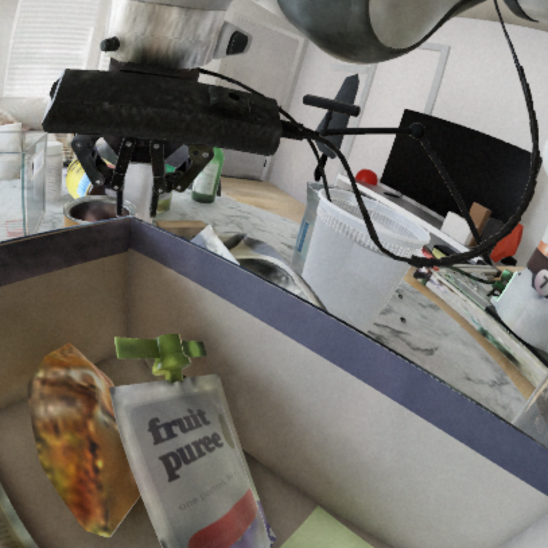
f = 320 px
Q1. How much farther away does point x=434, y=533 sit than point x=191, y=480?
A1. 2.2 centimeters.

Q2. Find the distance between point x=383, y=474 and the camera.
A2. 14.5 centimeters.

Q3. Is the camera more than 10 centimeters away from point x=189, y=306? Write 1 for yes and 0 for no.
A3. 1

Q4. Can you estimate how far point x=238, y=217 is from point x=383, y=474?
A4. 49.9 centimeters.

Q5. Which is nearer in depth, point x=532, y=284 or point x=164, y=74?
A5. Point x=164, y=74.

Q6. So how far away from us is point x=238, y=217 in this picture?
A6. 57.8 centimeters.

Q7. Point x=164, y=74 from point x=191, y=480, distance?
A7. 22.3 centimeters.

